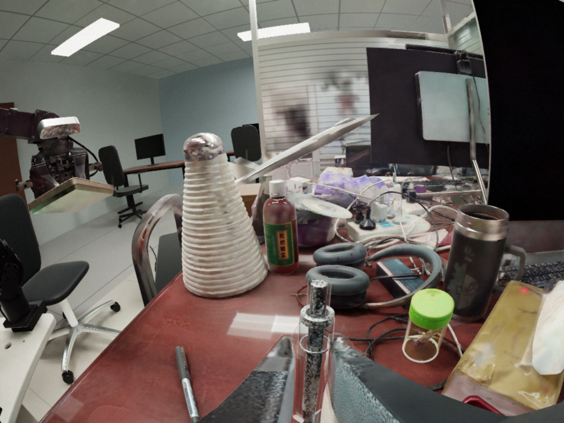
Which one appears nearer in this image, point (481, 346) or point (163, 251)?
point (481, 346)

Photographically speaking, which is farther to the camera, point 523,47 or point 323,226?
point 323,226

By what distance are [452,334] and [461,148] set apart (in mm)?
735

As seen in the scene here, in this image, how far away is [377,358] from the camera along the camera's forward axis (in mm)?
268

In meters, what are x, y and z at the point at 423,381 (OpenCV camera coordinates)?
(0.154, 0.185, 0.219)

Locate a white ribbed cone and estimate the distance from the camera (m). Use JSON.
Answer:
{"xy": [215, 255], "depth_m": 0.411}

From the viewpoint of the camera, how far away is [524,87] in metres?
0.238

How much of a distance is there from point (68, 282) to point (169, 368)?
1.136 metres

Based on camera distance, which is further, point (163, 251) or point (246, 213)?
point (163, 251)

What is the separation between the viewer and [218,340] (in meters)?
0.324

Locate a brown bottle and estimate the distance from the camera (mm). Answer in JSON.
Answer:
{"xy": [278, 231], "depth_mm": 457}

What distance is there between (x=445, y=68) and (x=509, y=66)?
0.580 m

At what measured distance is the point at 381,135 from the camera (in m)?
0.809

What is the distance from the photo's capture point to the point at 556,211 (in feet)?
0.866

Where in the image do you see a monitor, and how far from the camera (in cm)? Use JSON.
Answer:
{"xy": [449, 89], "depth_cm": 67.2}

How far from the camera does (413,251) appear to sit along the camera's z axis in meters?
0.427

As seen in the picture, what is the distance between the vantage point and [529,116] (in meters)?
0.247

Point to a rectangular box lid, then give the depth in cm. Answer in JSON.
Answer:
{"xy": [75, 200], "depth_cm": 29.7}

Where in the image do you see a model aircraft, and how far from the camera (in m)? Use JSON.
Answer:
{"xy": [240, 172], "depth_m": 0.587}

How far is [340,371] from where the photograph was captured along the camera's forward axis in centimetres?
5.7

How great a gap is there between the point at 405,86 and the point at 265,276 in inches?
28.94

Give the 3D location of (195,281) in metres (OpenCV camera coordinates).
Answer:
(-0.147, 0.119, 0.423)
